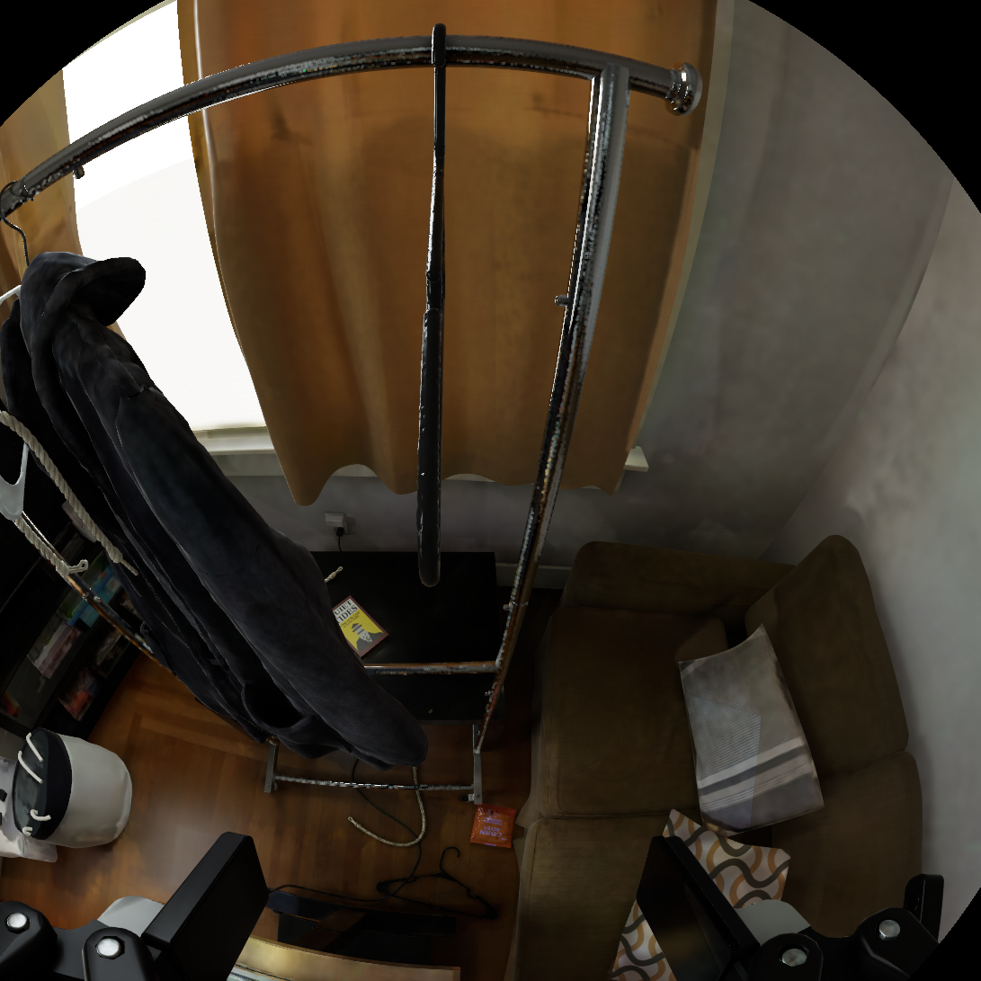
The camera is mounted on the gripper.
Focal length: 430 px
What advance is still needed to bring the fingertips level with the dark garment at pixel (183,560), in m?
0.223

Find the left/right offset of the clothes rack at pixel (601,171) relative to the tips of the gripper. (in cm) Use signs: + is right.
8.4

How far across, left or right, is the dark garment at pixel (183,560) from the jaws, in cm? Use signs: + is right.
-22.7

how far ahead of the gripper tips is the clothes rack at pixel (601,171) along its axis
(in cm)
8.4

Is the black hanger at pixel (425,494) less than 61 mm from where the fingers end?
No.

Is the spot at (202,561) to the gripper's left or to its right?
left

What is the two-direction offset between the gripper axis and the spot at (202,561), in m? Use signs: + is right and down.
[-0.162, -0.064]

